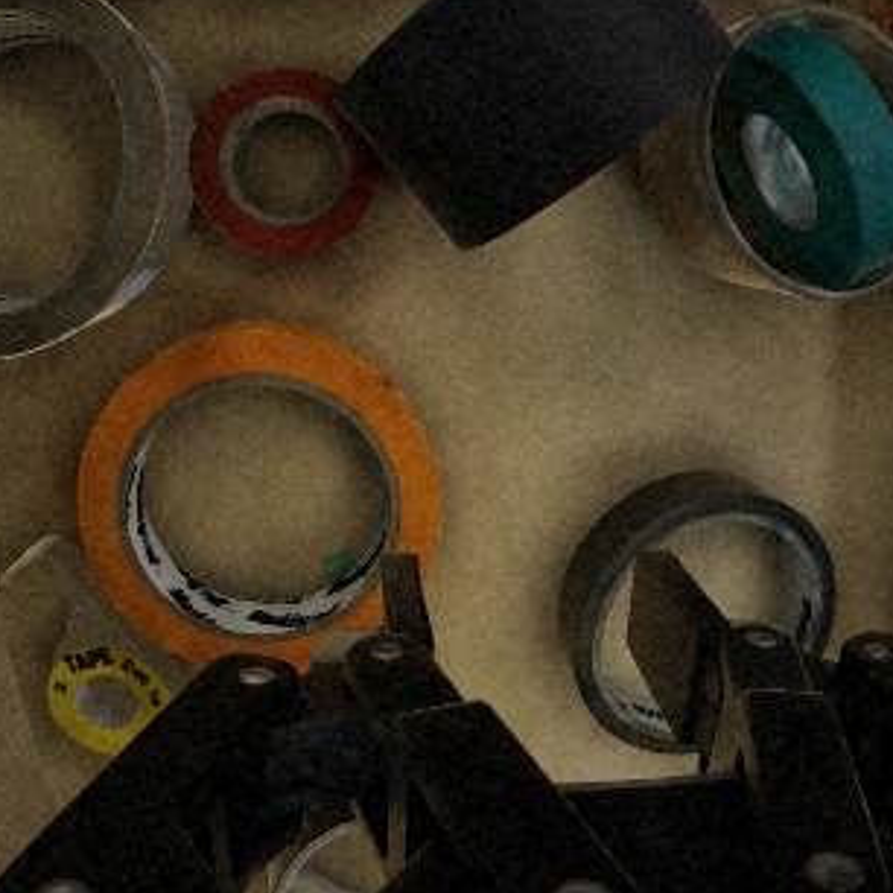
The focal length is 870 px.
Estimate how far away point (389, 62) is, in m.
0.167
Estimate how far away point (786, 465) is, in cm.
27.1
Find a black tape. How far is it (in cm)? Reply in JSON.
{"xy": [482, 77], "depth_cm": 16.0}
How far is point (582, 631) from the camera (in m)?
0.259
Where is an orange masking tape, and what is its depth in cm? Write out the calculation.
Position in the image: (354, 392)
Edge pixels: (105, 591), (408, 402)
Size in pixels = sqrt((408 - 105)^2 + (591 - 402)^2) = 357 px
Actual size: about 10.6 cm
Distance = focal length * actual size / size in pixels = 870 * 10.6 / 357 = 25.8 cm
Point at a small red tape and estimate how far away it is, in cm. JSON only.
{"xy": [223, 194], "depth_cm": 22.5}
